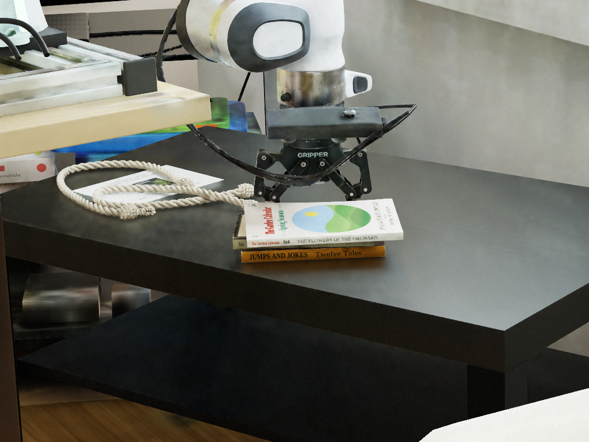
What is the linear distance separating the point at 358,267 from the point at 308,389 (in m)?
0.29

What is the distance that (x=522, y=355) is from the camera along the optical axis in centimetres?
210.2

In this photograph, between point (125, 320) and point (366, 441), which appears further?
point (125, 320)

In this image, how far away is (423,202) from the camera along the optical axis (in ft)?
8.35

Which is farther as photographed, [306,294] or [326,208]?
[326,208]

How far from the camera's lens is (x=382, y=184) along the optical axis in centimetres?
263.7

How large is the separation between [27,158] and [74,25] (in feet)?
0.99

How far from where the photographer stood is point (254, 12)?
2.26 metres

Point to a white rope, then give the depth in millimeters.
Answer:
[121,212], 2511 millimeters

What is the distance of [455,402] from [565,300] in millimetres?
346

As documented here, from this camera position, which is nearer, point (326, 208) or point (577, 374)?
point (326, 208)

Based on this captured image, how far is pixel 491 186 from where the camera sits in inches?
102.75

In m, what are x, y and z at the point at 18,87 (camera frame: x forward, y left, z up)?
(1.909, 0.284, 0.138)

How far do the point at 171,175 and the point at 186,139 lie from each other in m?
0.25

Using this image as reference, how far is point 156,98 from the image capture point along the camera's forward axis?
1.96m

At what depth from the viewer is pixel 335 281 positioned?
2241mm

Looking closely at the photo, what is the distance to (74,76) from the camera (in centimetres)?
194.2

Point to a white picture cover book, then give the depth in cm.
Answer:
(299,218), 233.8 cm

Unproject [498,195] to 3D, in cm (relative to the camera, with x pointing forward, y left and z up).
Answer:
(256.3, -28.2, 3.5)
